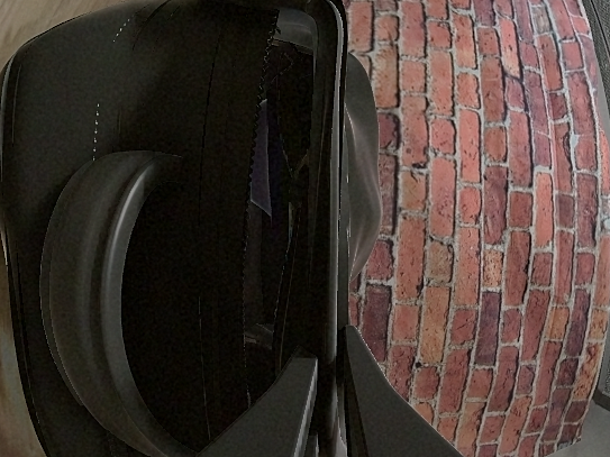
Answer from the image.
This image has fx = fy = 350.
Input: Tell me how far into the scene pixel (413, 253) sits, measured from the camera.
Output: 74.7 cm.
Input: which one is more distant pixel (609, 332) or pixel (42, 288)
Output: Pixel (609, 332).
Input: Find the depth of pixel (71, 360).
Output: 7.3 cm.
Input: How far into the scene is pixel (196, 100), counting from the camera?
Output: 9.7 cm.
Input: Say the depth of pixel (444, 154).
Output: 74.6 cm.
